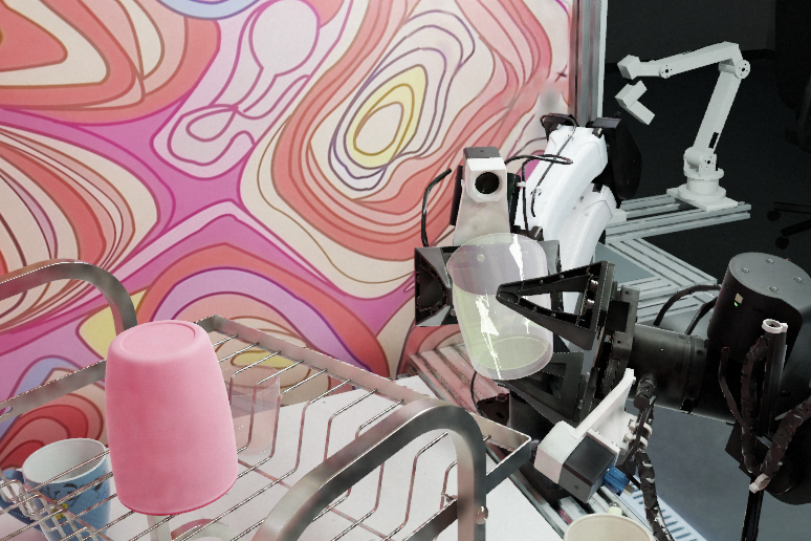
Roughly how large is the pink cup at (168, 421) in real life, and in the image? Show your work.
Actual size ≈ 11.9 cm
Opposite edges: (154, 322), (181, 513)
Size in pixels = √((181 - 154)² + (513 - 322)²) = 193 px
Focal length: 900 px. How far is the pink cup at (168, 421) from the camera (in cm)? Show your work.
Depth = focal length · actual size / size in pixels = 900 · 11.9 / 193 = 55.5 cm
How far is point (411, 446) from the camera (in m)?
1.121
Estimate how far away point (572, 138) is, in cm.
103.2
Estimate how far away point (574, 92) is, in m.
1.311
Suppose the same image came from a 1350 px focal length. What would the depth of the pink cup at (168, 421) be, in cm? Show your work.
Depth = focal length · actual size / size in pixels = 1350 · 11.9 / 193 = 83.2 cm
